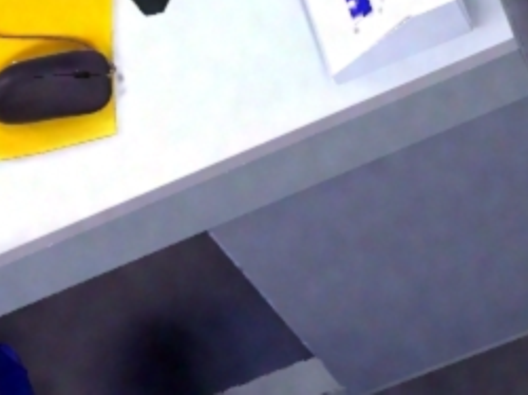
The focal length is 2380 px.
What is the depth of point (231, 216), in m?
2.105
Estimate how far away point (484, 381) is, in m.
2.679
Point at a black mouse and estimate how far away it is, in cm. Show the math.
Location: (72, 89)
Edge pixels: (43, 54), (53, 120)
Size in pixels = √((53 - 43)² + (120 - 54)²) = 67 px
Physical size ≈ 5.9 cm
Depth = focal length · physical size / size in pixels = 2380 · 5.9 / 67 = 209.6 cm
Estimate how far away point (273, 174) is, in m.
2.063
